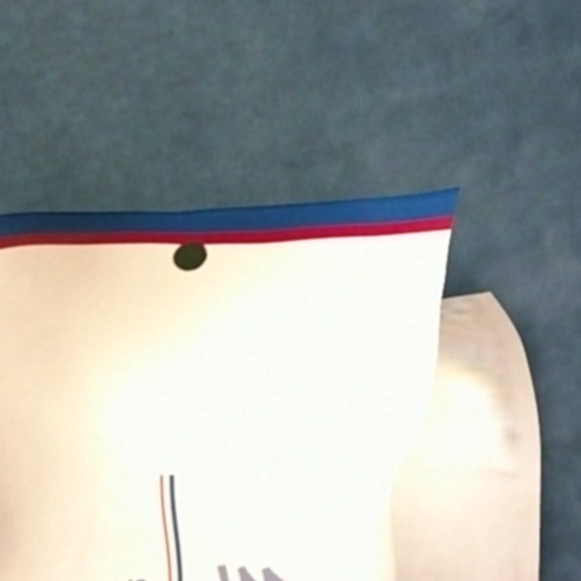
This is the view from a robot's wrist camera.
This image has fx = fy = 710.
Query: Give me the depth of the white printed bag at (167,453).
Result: 5.7 in
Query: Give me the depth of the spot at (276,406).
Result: 5.9 in
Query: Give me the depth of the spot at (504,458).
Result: 9.7 in
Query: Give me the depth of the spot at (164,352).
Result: 6.0 in
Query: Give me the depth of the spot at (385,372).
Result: 6.1 in
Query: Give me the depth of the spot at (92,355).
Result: 6.0 in
